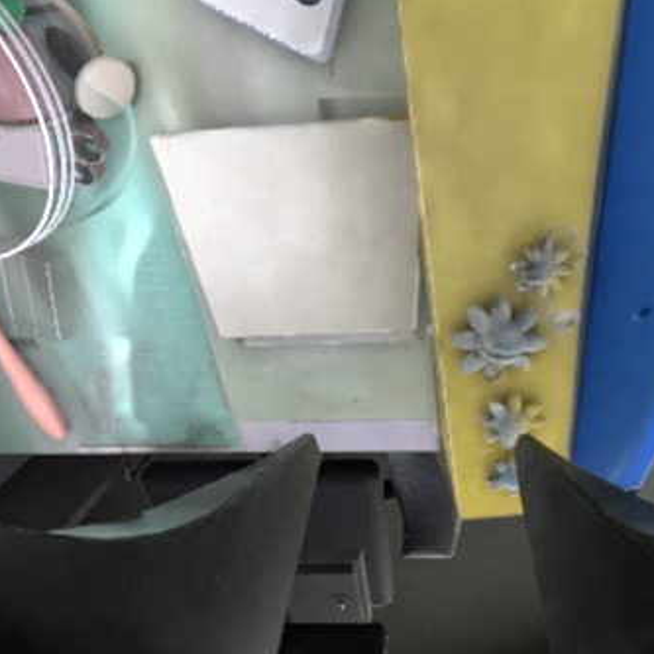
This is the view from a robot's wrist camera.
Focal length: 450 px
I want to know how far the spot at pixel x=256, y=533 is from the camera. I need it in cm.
approx. 10.1 centimetres
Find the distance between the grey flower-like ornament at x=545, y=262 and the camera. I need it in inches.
approx. 6.3 inches
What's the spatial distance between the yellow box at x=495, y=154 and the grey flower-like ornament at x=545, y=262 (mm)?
approx. 41 millimetres
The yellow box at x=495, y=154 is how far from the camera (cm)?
approx. 15.8 centimetres
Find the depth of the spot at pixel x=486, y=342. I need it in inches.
approx. 7.0 inches
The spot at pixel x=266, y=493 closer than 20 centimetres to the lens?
yes
